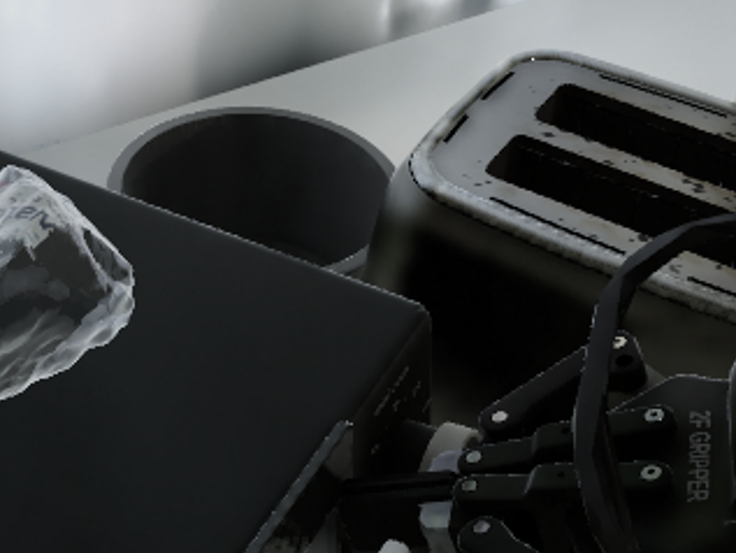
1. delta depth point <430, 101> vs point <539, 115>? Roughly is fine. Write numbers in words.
Thirteen inches.
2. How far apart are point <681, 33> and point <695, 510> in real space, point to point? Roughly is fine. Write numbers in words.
Twenty-eight inches.
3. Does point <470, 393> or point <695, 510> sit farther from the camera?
Point <470, 393>.
